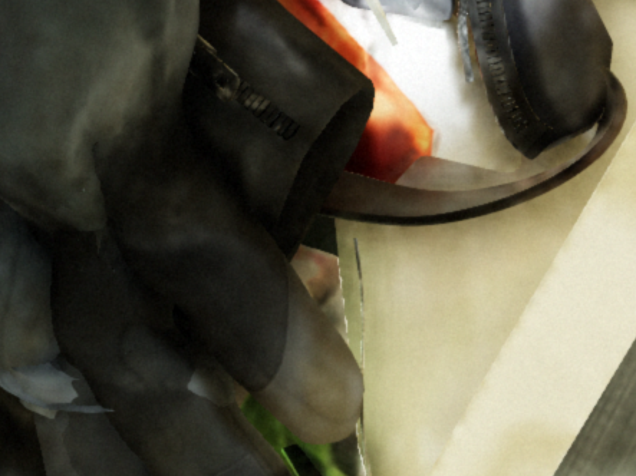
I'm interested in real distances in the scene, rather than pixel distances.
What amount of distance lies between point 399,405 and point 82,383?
7.1 centimetres

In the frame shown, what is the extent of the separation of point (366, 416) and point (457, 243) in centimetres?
4.6

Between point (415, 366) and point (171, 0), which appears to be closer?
point (171, 0)

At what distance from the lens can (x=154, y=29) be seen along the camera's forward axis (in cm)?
9.9

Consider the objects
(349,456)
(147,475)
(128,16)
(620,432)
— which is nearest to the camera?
(128,16)

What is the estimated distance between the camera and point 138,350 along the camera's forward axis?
5.19 inches

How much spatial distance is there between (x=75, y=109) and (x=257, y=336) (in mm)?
45

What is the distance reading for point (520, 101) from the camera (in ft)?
0.447

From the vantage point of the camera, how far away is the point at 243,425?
0.136m

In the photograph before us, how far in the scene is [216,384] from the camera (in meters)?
0.134

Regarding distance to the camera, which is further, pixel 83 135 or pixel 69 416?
pixel 69 416

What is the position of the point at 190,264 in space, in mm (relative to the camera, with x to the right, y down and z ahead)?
(-21, 4, 121)

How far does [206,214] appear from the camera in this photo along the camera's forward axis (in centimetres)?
12.4

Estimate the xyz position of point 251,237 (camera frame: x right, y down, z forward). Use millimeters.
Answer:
(-11, 0, 124)

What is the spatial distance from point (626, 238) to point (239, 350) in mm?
64

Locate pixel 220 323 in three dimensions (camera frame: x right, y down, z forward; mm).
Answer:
(-16, 14, 119)

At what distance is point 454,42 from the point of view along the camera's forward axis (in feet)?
0.538

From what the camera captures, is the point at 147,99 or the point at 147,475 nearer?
the point at 147,99

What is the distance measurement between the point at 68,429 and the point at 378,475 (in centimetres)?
7.1

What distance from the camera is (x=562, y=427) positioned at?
3.10 inches

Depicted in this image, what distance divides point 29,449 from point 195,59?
9.5 centimetres

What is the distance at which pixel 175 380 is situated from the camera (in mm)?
131

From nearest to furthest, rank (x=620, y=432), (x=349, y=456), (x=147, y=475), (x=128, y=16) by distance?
(x=128, y=16)
(x=147, y=475)
(x=349, y=456)
(x=620, y=432)
